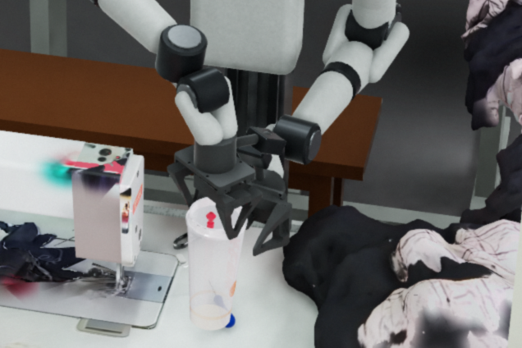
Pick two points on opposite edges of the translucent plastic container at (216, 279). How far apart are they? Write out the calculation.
Physical size: about 6.6 cm
Edges: (188, 277), (236, 281)
Size in the image = sqrt((236 - 188)^2 + (281 - 277)^2) = 48 px
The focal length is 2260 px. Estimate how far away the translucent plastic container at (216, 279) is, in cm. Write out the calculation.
Distance = focal length * physical size / size in the image = 2260 * 6.6 / 48 = 310.8 cm
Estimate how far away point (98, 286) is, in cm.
332.1
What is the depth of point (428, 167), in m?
4.914
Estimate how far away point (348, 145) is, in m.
4.165
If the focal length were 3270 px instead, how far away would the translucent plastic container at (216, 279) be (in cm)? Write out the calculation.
Distance = focal length * physical size / size in the image = 3270 * 6.6 / 48 = 449.6 cm
